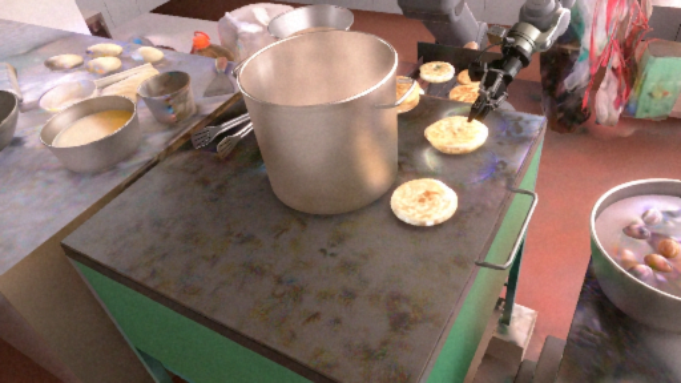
camera-to-big steel pot near 347,156 distance: 88 centimeters.
the green box near 655,69 range from camera: 213 centimeters.
camera depth of the metal can near 164,91: 139 centimeters.
the hanging red bag near 629,81 distance from lens: 225 centimeters.
range the metal can near 164,91 to the green box near 655,69: 197 centimeters.
depth reading for pixel 141,290: 92 centimeters.
the big steel pot near 347,156 / the pale pie near 475,134 distance: 34 centimeters.
